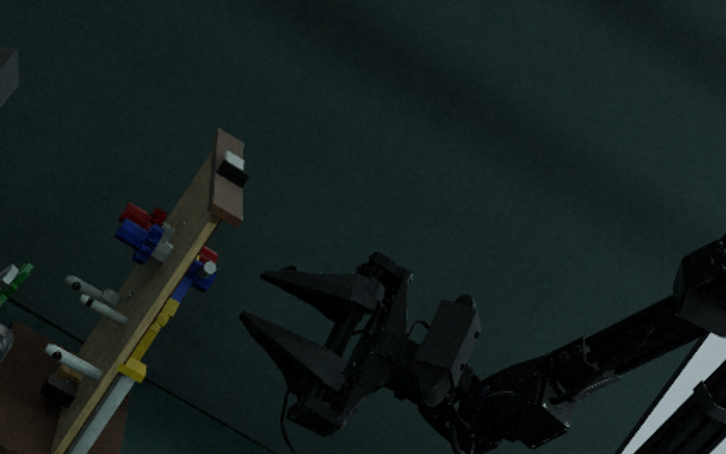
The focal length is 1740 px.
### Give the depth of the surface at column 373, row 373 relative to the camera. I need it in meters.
1.40 m

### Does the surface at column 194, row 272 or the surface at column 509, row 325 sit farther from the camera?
The surface at column 509, row 325

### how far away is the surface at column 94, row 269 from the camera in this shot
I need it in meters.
1.67 m

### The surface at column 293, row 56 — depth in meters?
1.62 m

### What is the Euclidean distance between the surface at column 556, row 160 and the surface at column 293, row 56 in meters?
0.27 m

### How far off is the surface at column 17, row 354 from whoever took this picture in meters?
1.52 m

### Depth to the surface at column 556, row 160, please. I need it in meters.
1.65 m

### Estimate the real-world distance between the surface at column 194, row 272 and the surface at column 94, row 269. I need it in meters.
0.28 m

